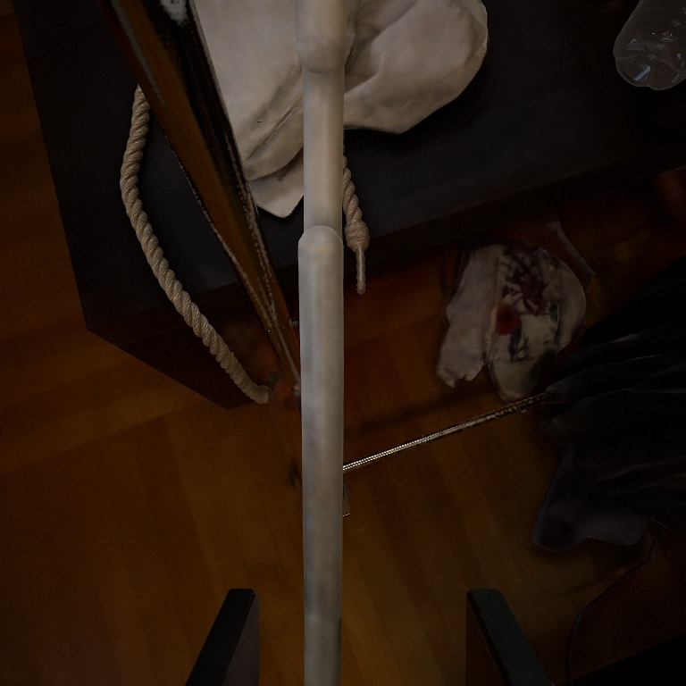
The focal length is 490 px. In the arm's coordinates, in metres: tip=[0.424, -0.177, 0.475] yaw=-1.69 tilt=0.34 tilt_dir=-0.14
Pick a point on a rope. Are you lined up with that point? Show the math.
Rope: at (218, 343)
Spot straight below the gripper: (341, 499)
Gap right in the picture ≈ -0.089 m
Gap up in the picture ≈ 0.119 m
Picture right, in the arm's axes = (cos(yaw), sin(yaw)) = (cos(-1.69), sin(-1.69)) = (-0.119, -0.993)
Picture up, in the arm's axes = (-sin(yaw), cos(yaw)) = (0.993, -0.119)
Move = gap right * picture right + gap up * picture up = -0.089 * (-0.119, -0.993) + 0.119 * (0.993, -0.119) = (0.129, 0.074) m
New position = tip + move = (0.424, -0.177) + (0.129, 0.074) = (0.553, -0.103) m
Distance to move = sqrt(0.129^2 + 0.074^2) = 0.149 m
Lined up (within 0.02 m)? 0.149 >= 0.02, so no
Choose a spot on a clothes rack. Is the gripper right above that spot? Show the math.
Clothes rack: at (204, 139)
Spot straight below the gripper: (341, 499)
Gap right in the picture ≈ -0.053 m
Gap up in the picture ≈ 0.148 m
Picture right, in the arm's axes = (cos(yaw), sin(yaw)) = (cos(-1.69), sin(-1.69)) = (-0.119, -0.993)
Picture up, in the arm's axes = (-sin(yaw), cos(yaw)) = (0.993, -0.119)
Move = gap right * picture right + gap up * picture up = -0.053 * (-0.119, -0.993) + 0.148 * (0.993, -0.119) = (0.153, 0.035) m
New position = tip + move = (0.424, -0.177) + (0.153, 0.035) = (0.577, -0.142) m
Distance to move = sqrt(0.153^2 + 0.035^2) = 0.157 m
Lined up (within 0.02 m)? 0.157 >= 0.02, so no
